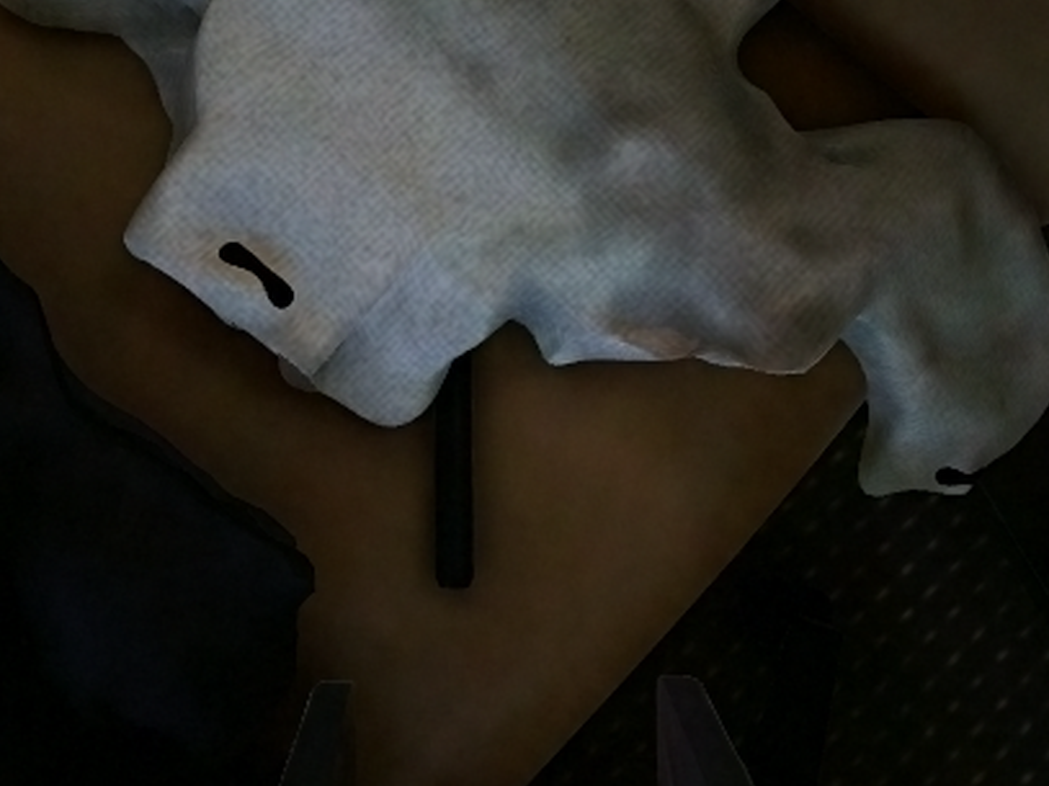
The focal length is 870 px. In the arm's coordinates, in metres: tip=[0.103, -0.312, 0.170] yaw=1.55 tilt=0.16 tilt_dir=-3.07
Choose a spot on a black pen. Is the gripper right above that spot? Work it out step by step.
Black pen: at (457, 570)
Going straight down, the gripper lands at: (496, 573)
Error right in the picture ≈ -0.010 m
Error up in the picture ≈ 0.004 m
Picture right, in the arm's axes = (cos(yaw), sin(yaw)) = (cos(1.55), sin(1.55)) = (0.021, 1.000)
Picture up, in the arm's axes = (-sin(yaw), cos(yaw)) = (-1.000, 0.021)
Move = error right * picture right + error up * picture up = -0.010 * (0.021, 1.000) + 0.004 * (-1.000, 0.021) = (-0.004, -0.010) m
New position = tip + move = (0.103, -0.312) + (-0.004, -0.010) = (0.099, -0.322) m
Distance to move = sqrt((-0.004)^2 + (-0.010)^2) = 0.011 m
Lined up (within 0.02 m)? 0.011 < 0.02, so yes
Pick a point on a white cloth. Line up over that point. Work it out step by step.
White cloth: at (393, 189)
Going straight down, the gripper lands at: (496, 573)
Error right in the picture ≈ -0.025 m
Error up in the picture ≈ 0.103 m
Picture right, in the arm's axes = (cos(yaw), sin(yaw)) = (cos(1.55), sin(1.55)) = (0.021, 1.000)
Picture up, in the arm's axes = (-sin(yaw), cos(yaw)) = (-1.000, 0.021)
Move = error right * picture right + error up * picture up = -0.025 * (0.021, 1.000) + 0.103 * (-1.000, 0.021) = (-0.104, -0.023) m
New position = tip + move = (0.103, -0.312) + (-0.104, -0.023) = (-0.001, -0.335) m
Distance to move = sqrt((-0.104)^2 + (-0.023)^2) = 0.107 m
Lined up already (within 0.02 m)? 0.107 >= 0.02, so no
